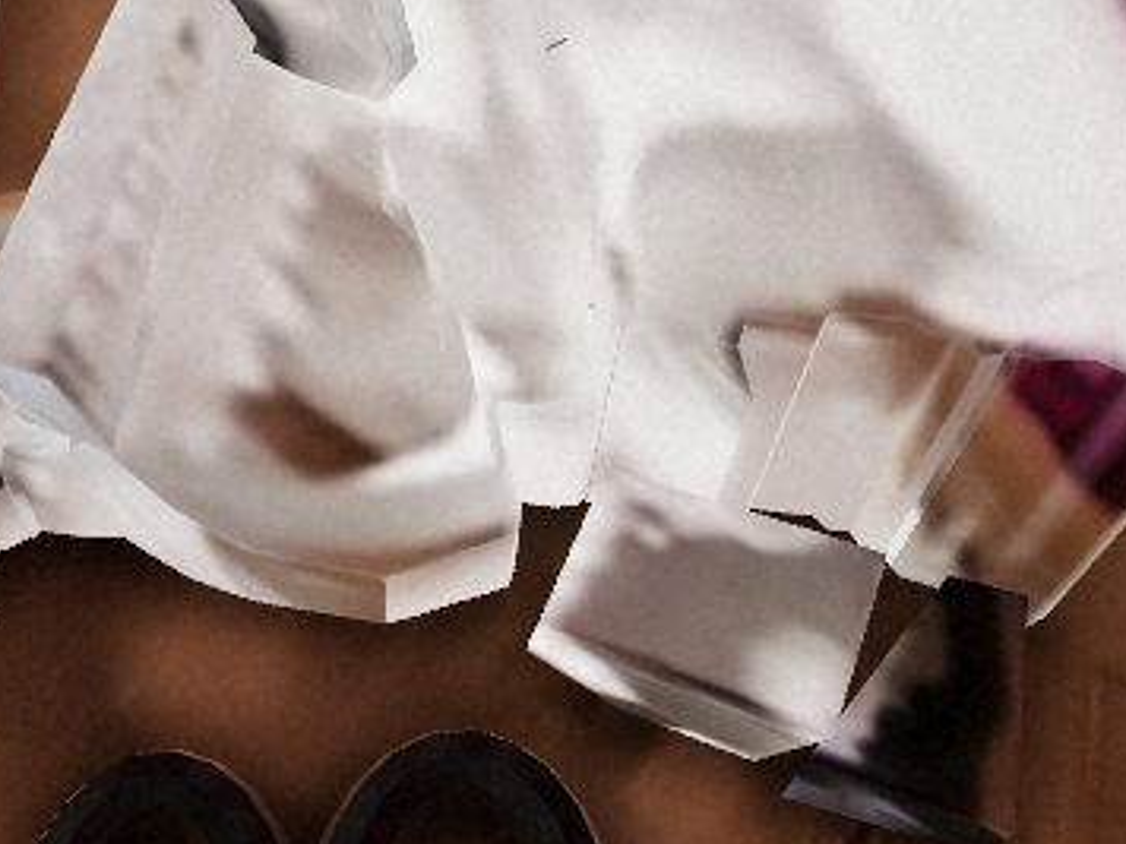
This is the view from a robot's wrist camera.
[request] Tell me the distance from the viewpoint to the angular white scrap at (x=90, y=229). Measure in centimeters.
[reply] Its depth is about 16.5 cm.
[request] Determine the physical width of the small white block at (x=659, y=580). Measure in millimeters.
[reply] Just about 34 mm.
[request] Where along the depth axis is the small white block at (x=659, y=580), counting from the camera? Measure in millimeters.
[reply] Estimated at 161 mm.
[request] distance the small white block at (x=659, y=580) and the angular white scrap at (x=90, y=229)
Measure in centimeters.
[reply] Around 7.5 cm.
